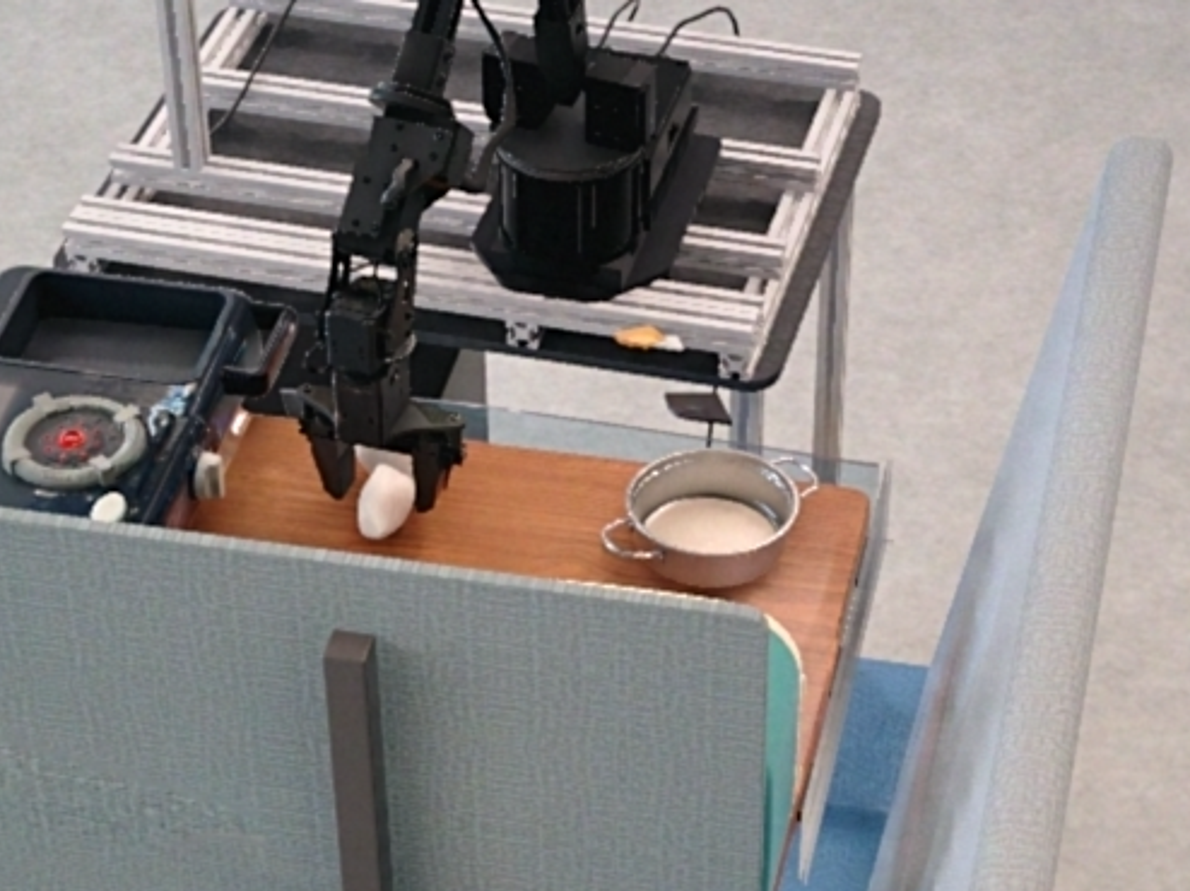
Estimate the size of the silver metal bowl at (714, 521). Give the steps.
Actual span ≈ 9.8 cm
Edge pixels: (641, 470), (784, 547)
Span in pixels = √((784 − 641)² + (547 − 470)²) = 162 px
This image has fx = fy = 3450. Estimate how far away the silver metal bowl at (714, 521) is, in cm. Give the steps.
Distance = focal length × actual span / span in pixels = 3450 × 9.8 / 162 = 208.7 cm
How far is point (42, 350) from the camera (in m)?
2.128
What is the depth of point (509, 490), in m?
2.048
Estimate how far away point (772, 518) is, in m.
2.024
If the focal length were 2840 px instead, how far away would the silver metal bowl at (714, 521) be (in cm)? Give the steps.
Distance = focal length × actual span / span in pixels = 2840 × 9.8 / 162 = 171.8 cm
